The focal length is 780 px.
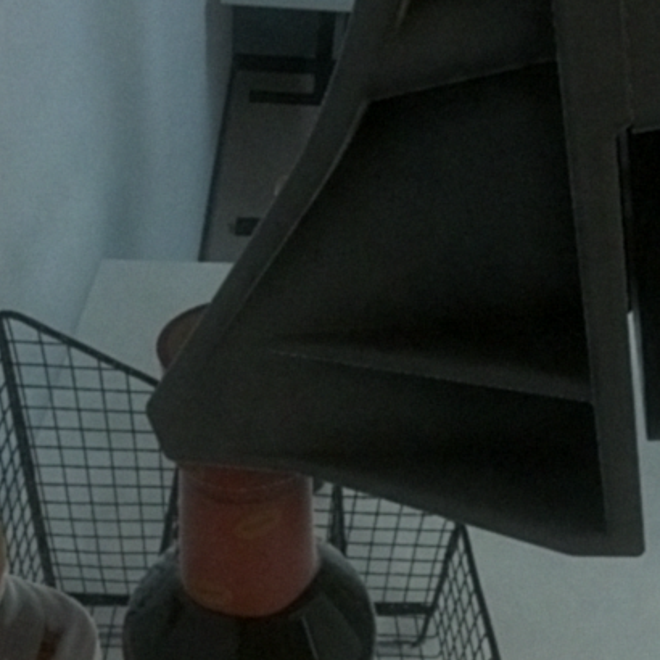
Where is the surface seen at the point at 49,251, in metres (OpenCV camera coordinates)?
(-0.233, -0.061, 0.634)

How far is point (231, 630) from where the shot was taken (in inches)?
6.38

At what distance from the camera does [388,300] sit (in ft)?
0.348

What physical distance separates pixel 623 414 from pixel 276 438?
5.8cm

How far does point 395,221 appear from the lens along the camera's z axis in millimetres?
100

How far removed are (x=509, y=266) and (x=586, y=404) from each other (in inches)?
0.88

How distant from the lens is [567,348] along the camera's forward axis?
0.092 metres

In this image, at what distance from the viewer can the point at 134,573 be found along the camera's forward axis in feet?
1.669

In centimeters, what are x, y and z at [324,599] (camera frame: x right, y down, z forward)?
(-0.2, 6.2, 17.3)

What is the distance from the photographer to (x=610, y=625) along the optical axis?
1.694 ft

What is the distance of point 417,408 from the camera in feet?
0.373

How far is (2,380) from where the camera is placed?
0.521 meters

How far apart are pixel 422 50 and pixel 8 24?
528mm

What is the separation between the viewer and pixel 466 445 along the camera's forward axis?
11.4 cm

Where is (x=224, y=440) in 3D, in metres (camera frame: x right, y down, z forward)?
(-0.018, 0.019, 0.129)
